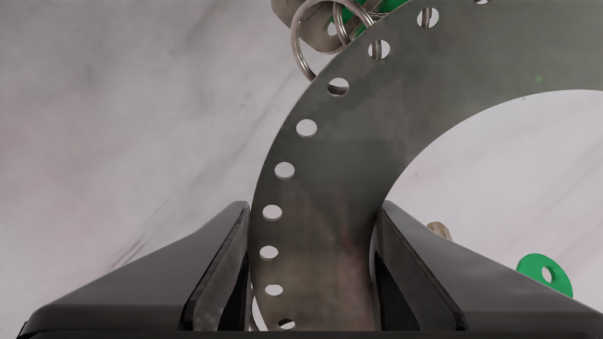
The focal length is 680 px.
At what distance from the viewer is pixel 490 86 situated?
0.131 m

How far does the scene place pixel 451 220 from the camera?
1.278 ft

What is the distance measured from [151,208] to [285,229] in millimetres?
173

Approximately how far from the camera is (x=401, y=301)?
14.4 cm

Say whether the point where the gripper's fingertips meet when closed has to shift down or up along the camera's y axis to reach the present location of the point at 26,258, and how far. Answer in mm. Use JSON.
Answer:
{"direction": "down", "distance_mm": 25}

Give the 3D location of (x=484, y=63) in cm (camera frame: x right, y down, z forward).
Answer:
(3.5, -2.0, 12.8)

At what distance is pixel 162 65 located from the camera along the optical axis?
0.895ft

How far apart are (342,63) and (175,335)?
67mm

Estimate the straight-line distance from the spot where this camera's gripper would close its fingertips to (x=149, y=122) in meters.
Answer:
0.146

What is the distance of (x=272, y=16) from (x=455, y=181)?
152mm

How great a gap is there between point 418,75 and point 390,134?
13 millimetres

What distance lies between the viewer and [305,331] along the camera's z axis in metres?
0.079

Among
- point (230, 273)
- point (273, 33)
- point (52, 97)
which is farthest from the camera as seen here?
point (273, 33)

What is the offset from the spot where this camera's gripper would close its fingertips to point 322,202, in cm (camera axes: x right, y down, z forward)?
(0.2, -0.7, -1.5)

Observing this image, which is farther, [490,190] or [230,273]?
[490,190]

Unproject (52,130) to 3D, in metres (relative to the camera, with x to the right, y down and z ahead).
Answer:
(-0.099, -0.016, 0.269)

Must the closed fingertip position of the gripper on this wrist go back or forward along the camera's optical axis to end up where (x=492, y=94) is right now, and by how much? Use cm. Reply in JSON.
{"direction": "back", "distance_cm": 2.7}

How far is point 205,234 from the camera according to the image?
0.401ft

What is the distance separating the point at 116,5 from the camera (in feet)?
0.831

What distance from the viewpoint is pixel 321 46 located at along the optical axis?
0.459ft

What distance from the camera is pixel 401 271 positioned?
0.383 ft

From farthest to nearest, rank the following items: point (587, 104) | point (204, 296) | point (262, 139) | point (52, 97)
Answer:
point (587, 104)
point (262, 139)
point (52, 97)
point (204, 296)

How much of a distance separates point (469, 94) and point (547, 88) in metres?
0.015

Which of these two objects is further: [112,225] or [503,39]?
[112,225]

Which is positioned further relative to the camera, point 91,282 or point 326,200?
point 326,200

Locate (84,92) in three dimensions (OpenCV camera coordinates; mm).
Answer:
(-86, -30, 266)

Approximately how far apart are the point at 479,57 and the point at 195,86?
0.572 ft
